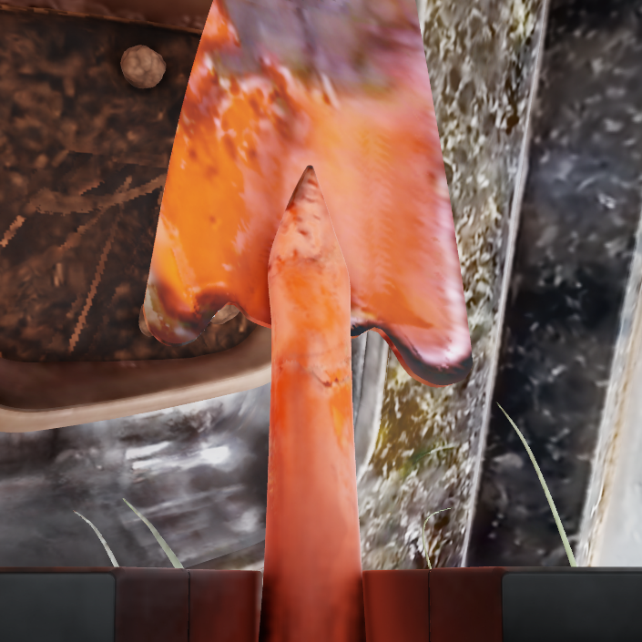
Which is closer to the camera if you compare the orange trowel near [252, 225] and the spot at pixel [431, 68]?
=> The closer one is the orange trowel near [252, 225].
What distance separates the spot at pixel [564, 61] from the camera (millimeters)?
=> Somewhere near 373 mm.
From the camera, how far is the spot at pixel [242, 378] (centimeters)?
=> The spot at pixel [242, 378] sits about 28.9 cm away.
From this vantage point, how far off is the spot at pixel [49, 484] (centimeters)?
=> Maybe 39.6 cm.
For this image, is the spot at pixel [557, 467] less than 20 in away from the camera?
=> yes
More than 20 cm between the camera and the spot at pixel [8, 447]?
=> yes
